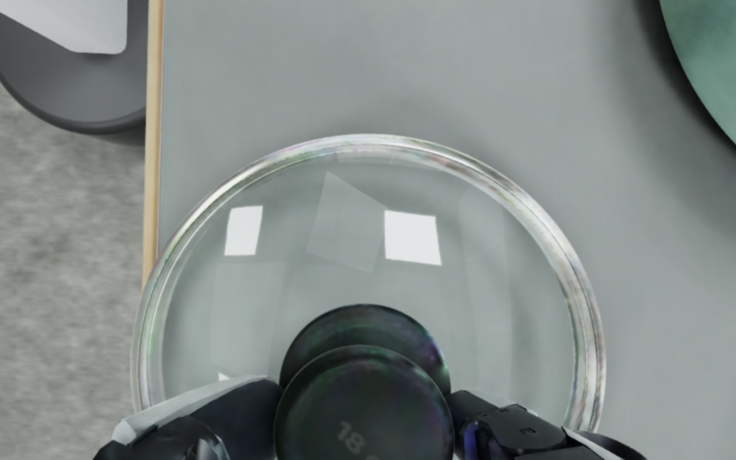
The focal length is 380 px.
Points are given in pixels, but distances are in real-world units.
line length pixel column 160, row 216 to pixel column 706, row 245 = 0.28 metres
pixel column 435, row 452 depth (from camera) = 0.10 metres
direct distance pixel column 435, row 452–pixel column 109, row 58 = 0.91 metres
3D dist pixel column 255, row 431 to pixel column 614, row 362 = 0.18 metres
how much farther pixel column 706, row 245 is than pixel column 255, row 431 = 0.09 metres
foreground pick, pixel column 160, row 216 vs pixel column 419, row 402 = pixel column 419, row 402
